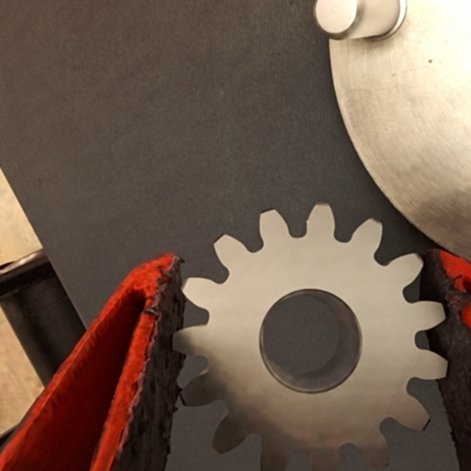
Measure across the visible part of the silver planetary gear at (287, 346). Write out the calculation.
Physical size ≈ 3.5 cm
Edge pixels: (181, 352), (414, 340)
Apparent size = √((414 − 181)² + (352 − 340)²) = 233 px
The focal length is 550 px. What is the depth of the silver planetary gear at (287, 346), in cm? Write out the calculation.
Depth = focal length × physical size ÷ apparent size = 550 × 3.5 ÷ 233 = 8.3 cm
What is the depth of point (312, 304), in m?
0.21
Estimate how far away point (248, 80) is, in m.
0.20
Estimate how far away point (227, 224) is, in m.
0.23
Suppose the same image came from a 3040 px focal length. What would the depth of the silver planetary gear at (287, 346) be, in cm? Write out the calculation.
Depth = focal length × physical size ÷ apparent size = 3040 × 3.5 ÷ 233 = 45.7 cm
